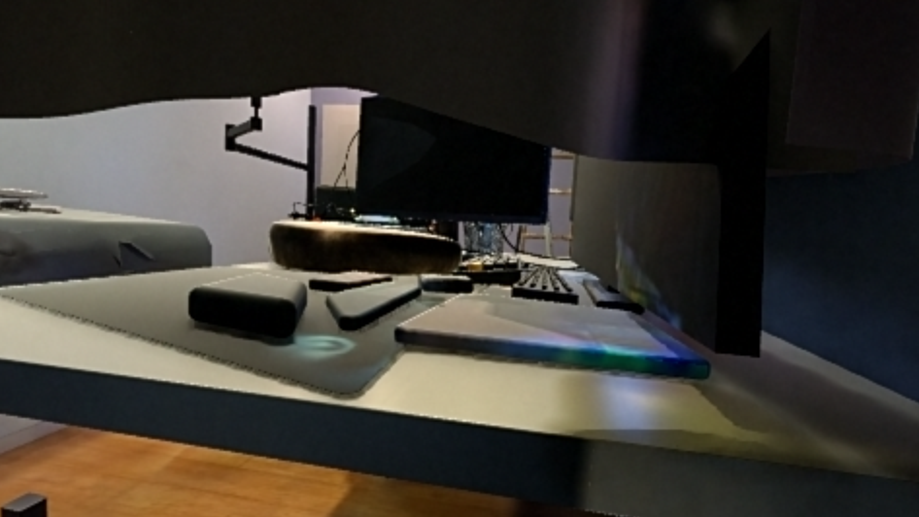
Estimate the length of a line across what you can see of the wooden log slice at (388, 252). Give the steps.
True size ≈ 33.8 cm
Edges: (268, 243), (461, 258)
Size in the image = √((461 - 268)² + (258 - 243)²) = 194 px
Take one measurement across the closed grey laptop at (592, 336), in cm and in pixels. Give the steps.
True size ≈ 19.5 cm
Edges: (418, 315), (689, 348)
Size in the image = √((689 - 418)² + (348 - 315)²) = 273 px
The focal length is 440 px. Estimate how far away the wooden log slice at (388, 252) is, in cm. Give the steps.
Depth = focal length × true size / size in the image = 440 × 33.8 / 194 = 76.7 cm
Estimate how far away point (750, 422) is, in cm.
20.9
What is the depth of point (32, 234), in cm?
149.1
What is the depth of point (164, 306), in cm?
38.1
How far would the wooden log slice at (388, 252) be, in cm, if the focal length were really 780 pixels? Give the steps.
Depth = focal length × true size / size in the image = 780 × 33.8 / 194 = 135.9 cm
